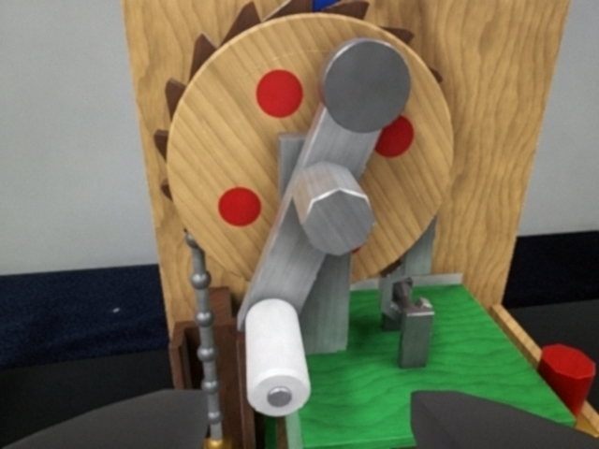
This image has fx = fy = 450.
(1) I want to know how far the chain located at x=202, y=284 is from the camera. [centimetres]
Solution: 15 centimetres
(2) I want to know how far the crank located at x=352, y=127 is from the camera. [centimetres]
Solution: 11 centimetres
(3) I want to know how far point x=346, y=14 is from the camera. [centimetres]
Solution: 13 centimetres
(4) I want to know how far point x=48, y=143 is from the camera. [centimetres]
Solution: 55 centimetres
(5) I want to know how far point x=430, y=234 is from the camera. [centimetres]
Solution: 16 centimetres
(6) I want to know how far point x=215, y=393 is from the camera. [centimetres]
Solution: 18 centimetres
